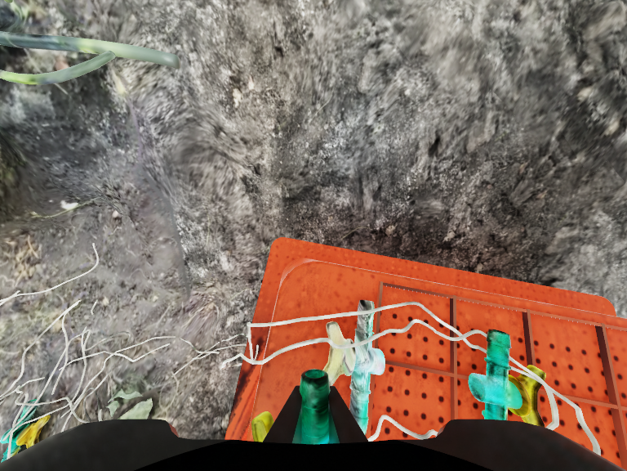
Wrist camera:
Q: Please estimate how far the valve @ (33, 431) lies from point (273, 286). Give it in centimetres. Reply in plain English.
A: Straight line: 52.7 centimeters.
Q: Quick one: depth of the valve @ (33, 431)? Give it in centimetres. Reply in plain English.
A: Approximately 34.7 centimeters.
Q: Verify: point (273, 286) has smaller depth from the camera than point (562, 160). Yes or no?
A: Yes.
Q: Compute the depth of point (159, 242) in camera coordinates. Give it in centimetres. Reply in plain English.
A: 39.7 centimeters from the camera.
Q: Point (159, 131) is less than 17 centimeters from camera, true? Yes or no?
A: No.
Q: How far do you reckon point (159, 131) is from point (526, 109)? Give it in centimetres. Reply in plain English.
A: Around 68.5 centimeters, point to point.
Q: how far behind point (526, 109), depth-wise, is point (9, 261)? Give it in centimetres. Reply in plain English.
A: Roughly 5.6 centimeters.
